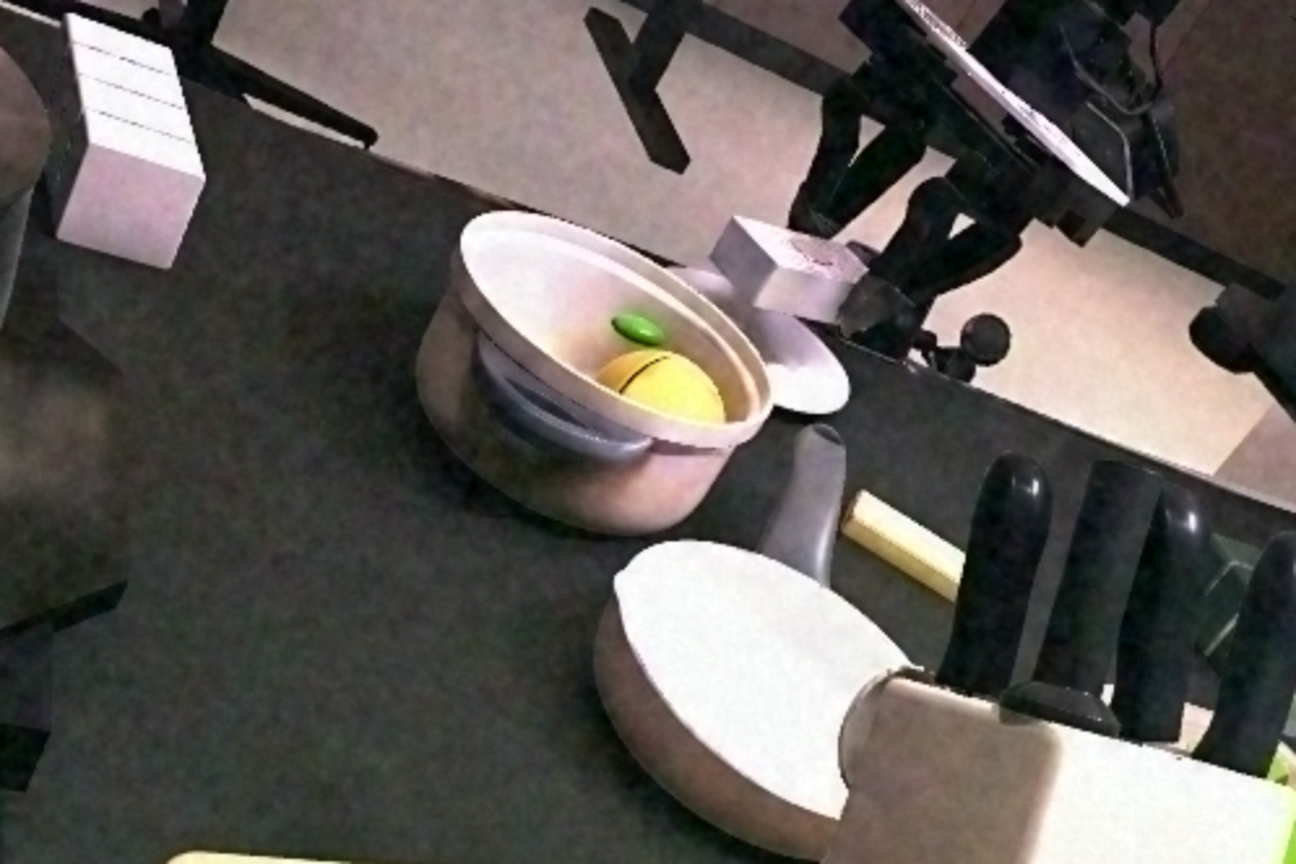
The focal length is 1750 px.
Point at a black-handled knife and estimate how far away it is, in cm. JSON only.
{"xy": [995, 594], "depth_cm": 38.0}
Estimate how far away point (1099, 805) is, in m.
0.348
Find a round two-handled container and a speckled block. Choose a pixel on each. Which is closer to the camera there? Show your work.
Round two-handled container: pixel (542, 409), depth ≈ 53.4 cm
Speckled block: pixel (782, 264), depth ≈ 70.3 cm
Comparison: 53.4 < 70.3
Closer: round two-handled container
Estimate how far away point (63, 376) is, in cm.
43.5
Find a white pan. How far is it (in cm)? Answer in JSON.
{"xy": [680, 641], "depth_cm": 55.4}
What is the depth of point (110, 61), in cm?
57.6
